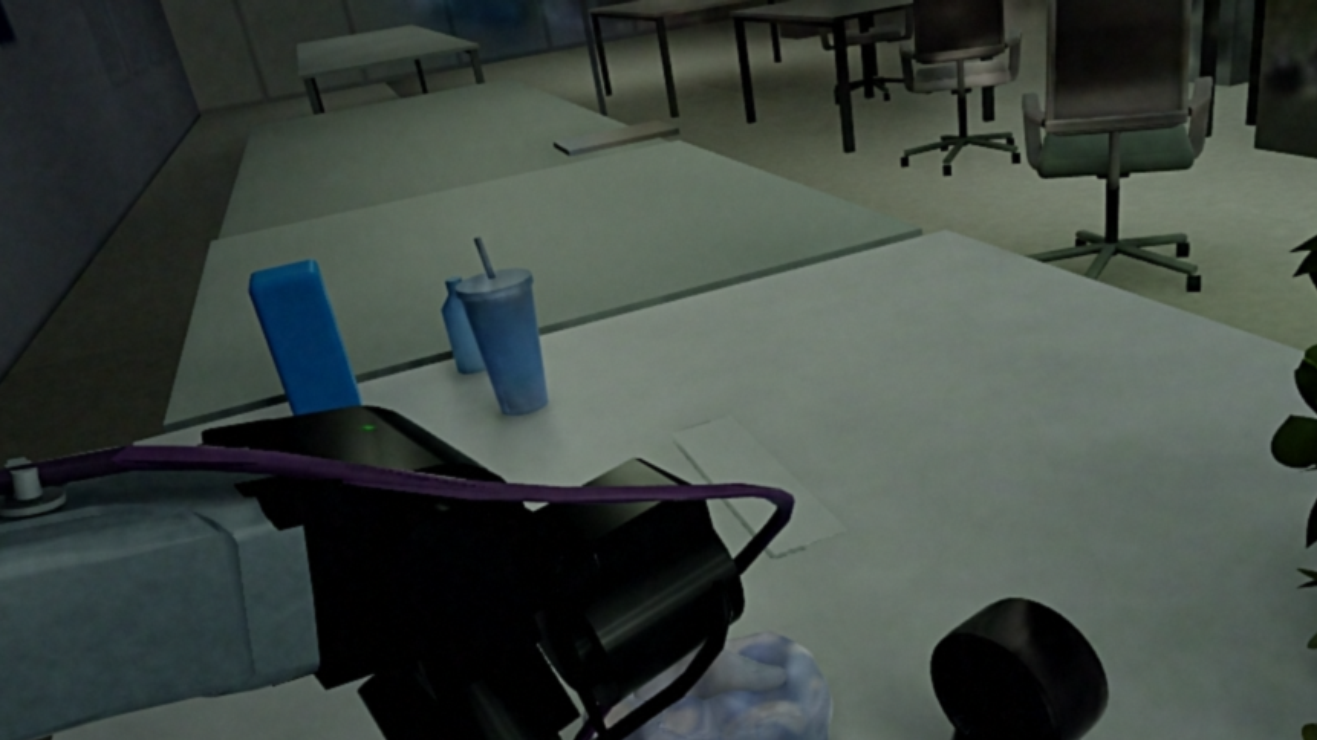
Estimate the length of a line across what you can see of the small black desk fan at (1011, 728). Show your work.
Physical span ≈ 9.1 cm
Opposite edges: (950, 738), (1102, 715)
Span in pixels = √((1102 − 950)² + (738 − 715)²) = 154 px
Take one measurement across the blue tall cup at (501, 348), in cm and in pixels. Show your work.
Physical span ≈ 18.2 cm
Opposite edges: (492, 266), (510, 415)
Span in pixels = √((510 − 492)² + (415 − 266)²) = 150 px
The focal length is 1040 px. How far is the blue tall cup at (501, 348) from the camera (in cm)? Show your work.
Depth = focal length × physical span ÷ span in pixels = 1040 × 18.2 ÷ 150 = 126.2 cm
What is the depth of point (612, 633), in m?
0.349
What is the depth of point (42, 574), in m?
0.237
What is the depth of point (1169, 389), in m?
1.100
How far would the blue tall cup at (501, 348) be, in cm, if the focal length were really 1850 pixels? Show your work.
Depth = focal length × physical span ÷ span in pixels = 1850 × 18.2 ÷ 150 = 224.5 cm
